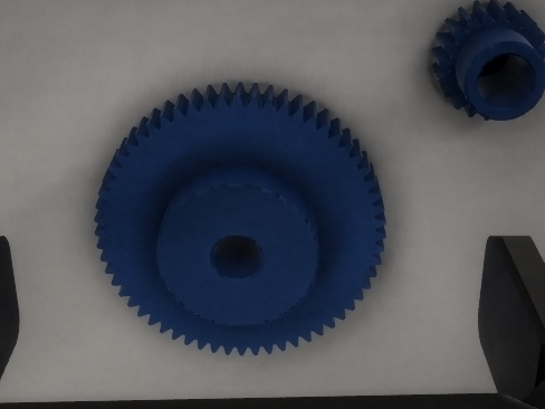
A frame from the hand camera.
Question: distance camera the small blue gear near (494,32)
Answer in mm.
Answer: roughly 179 mm

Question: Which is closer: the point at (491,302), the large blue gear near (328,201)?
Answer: the point at (491,302)

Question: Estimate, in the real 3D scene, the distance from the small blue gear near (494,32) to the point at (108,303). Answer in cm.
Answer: roughly 10.7 cm

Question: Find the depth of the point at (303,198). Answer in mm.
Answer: roughly 196 mm

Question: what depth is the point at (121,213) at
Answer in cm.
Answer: roughly 20.0 cm

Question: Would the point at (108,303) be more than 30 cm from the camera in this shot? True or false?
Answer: false

